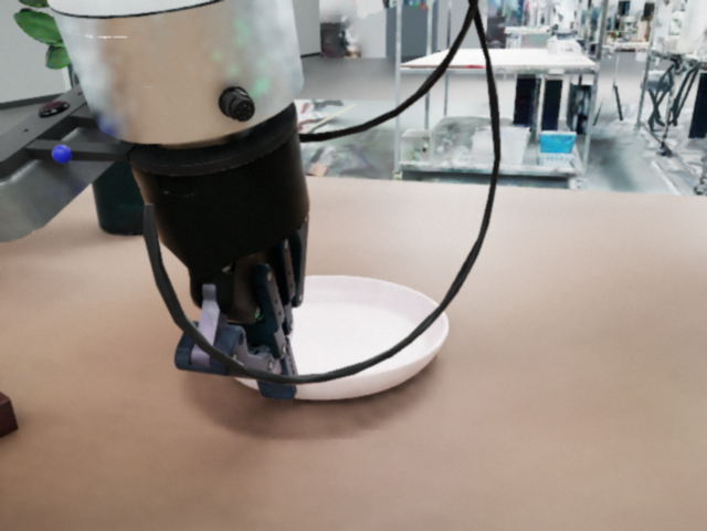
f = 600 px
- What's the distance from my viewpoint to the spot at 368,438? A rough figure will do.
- 14 inches
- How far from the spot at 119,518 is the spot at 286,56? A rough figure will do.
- 9 inches
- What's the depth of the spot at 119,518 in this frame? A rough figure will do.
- 12 inches
